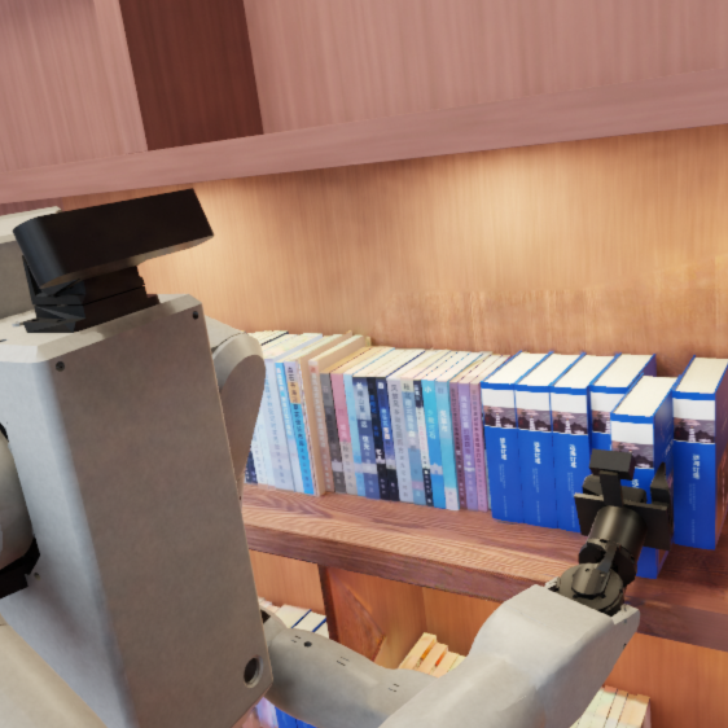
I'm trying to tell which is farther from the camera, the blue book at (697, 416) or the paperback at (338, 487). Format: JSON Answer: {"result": "paperback"}
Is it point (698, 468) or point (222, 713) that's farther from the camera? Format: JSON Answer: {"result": "point (698, 468)"}
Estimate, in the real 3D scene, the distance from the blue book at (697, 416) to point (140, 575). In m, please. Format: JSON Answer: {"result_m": 0.677}
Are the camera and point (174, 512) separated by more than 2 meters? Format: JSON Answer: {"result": false}
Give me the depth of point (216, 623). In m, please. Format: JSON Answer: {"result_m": 0.739}
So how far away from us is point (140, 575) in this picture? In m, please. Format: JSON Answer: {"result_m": 0.653}
